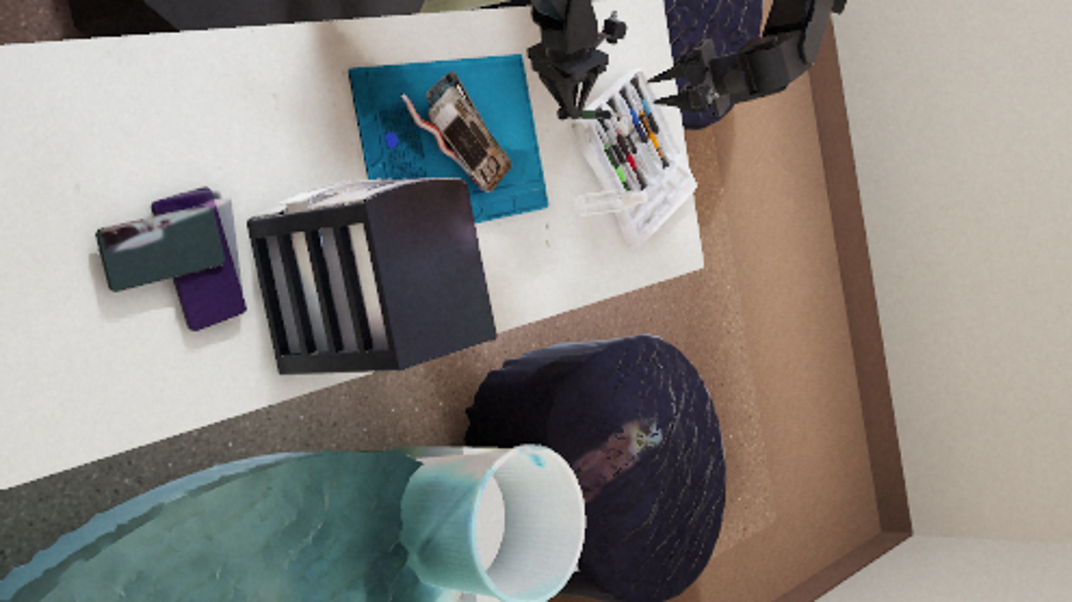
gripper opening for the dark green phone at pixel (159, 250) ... 7 centimeters
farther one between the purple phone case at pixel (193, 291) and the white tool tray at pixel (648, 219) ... the white tool tray
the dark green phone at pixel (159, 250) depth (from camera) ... 160 centimeters
